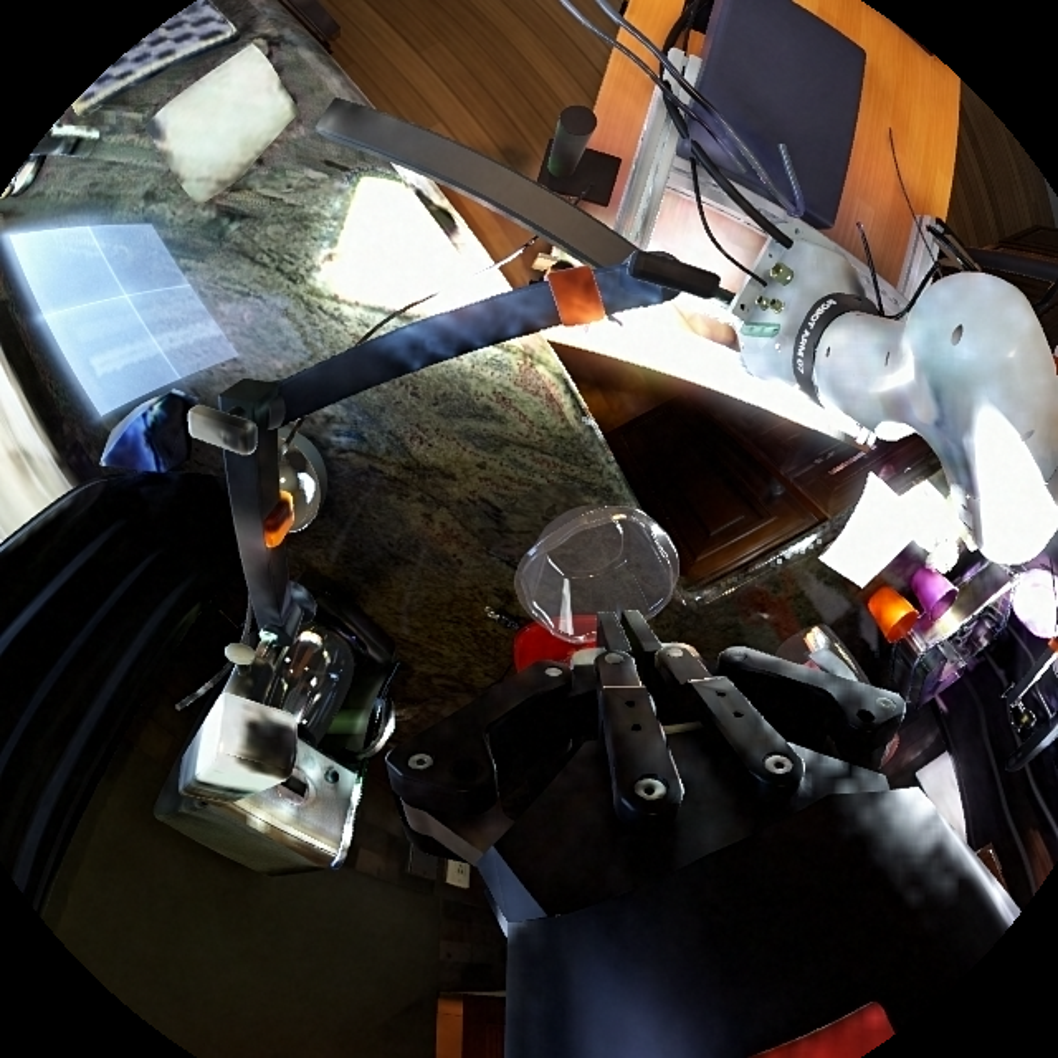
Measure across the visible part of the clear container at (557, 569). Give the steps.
Physical size ≈ 17.7 cm
Edge pixels: (519, 600), (670, 540)
Apparent size = √((670 - 519)² + (600 - 540)²) = 162 px
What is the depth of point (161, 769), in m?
0.366
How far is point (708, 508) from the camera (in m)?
0.770
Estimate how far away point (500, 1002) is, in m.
0.405
